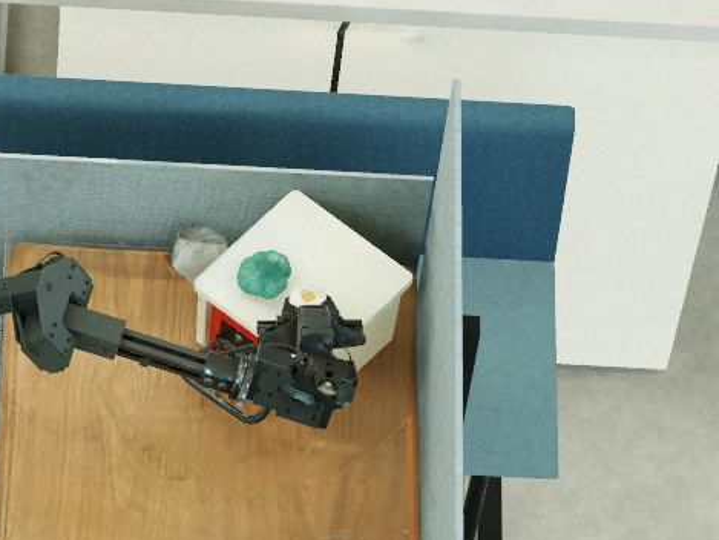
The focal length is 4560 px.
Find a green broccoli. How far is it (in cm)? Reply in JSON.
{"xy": [267, 281], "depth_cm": 437.5}
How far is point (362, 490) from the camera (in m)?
4.402
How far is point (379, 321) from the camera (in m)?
4.437
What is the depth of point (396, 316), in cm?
446.9
